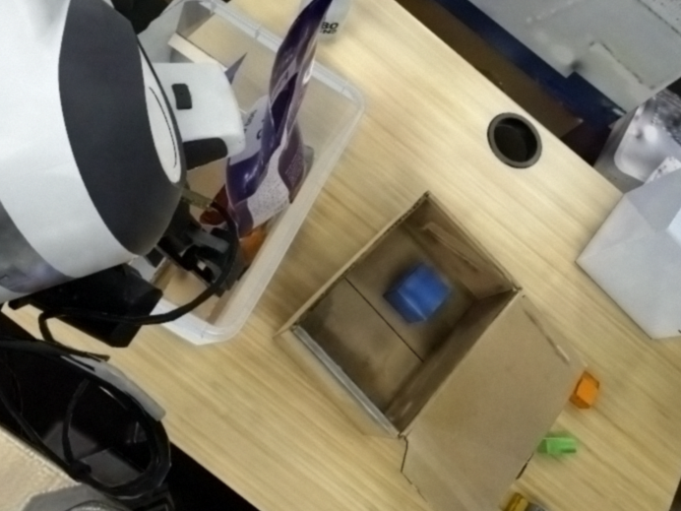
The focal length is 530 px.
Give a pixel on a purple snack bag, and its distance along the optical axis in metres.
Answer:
(252,187), 0.494 metres

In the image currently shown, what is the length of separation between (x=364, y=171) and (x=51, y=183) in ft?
1.906

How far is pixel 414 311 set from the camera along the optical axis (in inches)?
25.35

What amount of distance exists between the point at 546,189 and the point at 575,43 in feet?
1.190

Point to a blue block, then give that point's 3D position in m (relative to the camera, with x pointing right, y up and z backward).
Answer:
(413, 294), at (0.088, -0.047, -0.643)

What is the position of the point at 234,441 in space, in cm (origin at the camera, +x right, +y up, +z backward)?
(-11.8, -20.7, -59.7)

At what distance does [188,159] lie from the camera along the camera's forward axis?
316 mm

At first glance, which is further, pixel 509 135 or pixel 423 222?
pixel 509 135

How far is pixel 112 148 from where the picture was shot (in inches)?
7.10

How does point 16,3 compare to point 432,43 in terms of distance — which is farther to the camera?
point 432,43

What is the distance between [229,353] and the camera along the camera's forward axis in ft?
2.033

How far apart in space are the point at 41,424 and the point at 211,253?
117.3cm

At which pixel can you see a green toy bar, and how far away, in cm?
[558,443], 68.5 cm

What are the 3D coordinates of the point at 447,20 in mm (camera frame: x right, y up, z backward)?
(223, 492, -1108)

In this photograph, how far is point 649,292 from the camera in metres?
0.733

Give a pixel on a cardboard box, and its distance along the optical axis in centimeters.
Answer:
[388, 373], 66.5 centimeters

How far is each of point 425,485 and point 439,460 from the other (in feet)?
0.096

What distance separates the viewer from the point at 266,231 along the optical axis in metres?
0.629

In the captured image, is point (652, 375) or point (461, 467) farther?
point (652, 375)

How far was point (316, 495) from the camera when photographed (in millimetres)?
607

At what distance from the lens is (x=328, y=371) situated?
0.546 metres
